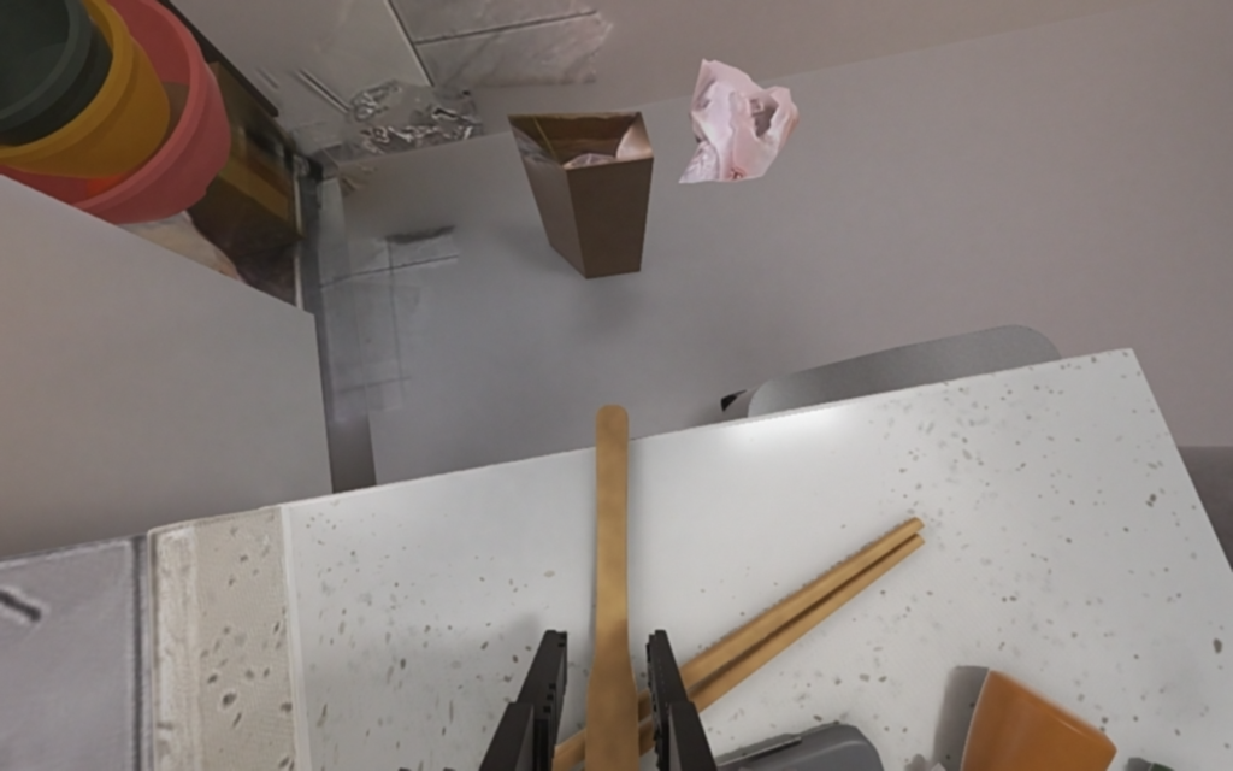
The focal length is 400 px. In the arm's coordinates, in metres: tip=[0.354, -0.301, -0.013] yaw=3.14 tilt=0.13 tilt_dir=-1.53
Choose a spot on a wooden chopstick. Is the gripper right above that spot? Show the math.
Wooden chopstick: at (747, 639)
Where the gripper would land: (607, 626)
Error right in the image ≈ 0.054 m
Error up in the image ≈ -0.006 m
Image right, in the arm's axes = (cos(yaw), sin(yaw)) = (cos(3.14), sin(3.14)) = (-1.000, 0.002)
Image up, in the arm's axes = (-sin(yaw), cos(yaw)) = (-0.002, -1.000)
Move = error right × image right + error up × image up = 0.054 × (-1.000, 0.002) + (-0.006) × (-0.002, -1.000) = (-0.054, 0.006) m
Goal = tip + move = (0.354, -0.301) + (-0.054, 0.006) = (0.300, -0.295) m
Distance to move = √((-0.054)² + 0.006²) = 0.054 m
Lined up (within 0.02 m)? 0.054 ≥ 0.02, so no
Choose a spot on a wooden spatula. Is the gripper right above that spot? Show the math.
Wooden spatula: at (602, 733)
Where the gripper would land: (607, 626)
Error right in the image ≈ -0.002 m
Error up in the image ≈ -0.035 m
Image right, in the arm's axes = (cos(yaw), sin(yaw)) = (cos(3.14), sin(3.14)) = (-1.000, 0.002)
Image up, in the arm's axes = (-sin(yaw), cos(yaw)) = (-0.002, -1.000)
Move = error right × image right + error up × image up = -0.002 × (-1.000, 0.002) + (-0.035) × (-0.002, -1.000) = (0.002, 0.035) m
Goal = tip + move = (0.354, -0.301) + (0.002, 0.035) = (0.356, -0.266) m
Distance to move = √(0.002² + 0.035²) = 0.035 m
Lined up (within 0.02 m)? 0.035 ≥ 0.02, so no
